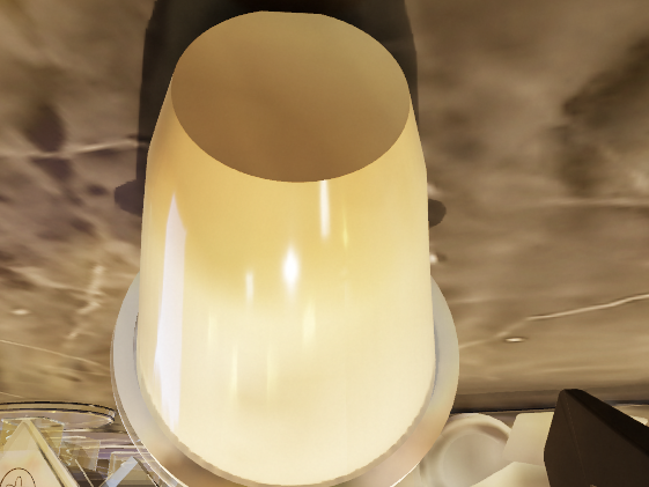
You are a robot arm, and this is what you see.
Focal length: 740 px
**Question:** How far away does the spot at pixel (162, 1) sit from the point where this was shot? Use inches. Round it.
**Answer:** Around 6 in

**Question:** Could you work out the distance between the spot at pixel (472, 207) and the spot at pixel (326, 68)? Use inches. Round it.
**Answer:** Around 4 in

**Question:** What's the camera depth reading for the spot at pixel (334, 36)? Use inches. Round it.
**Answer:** Around 6 in

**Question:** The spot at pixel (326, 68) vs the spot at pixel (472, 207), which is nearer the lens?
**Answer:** The spot at pixel (326, 68)

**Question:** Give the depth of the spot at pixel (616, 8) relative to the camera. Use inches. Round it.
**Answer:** Around 6 in

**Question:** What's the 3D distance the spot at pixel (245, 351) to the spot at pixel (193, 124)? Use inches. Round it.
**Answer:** Around 2 in

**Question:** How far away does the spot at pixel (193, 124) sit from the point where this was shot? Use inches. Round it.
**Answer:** Around 5 in

